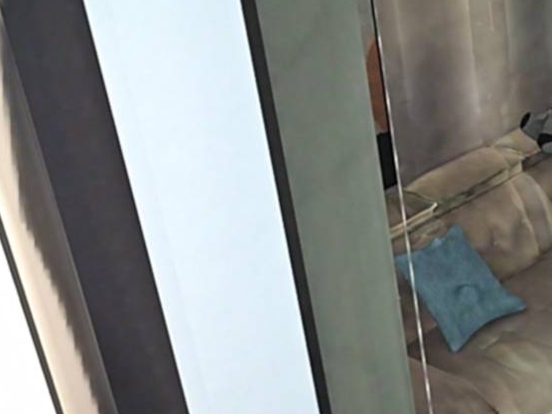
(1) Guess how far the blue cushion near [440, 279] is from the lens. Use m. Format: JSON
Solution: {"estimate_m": 3.24}
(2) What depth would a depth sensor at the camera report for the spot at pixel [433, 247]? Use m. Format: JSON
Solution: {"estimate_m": 3.34}
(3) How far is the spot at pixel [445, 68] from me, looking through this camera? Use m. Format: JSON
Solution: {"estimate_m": 3.79}
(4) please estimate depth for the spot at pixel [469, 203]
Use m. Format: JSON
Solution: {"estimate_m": 3.69}
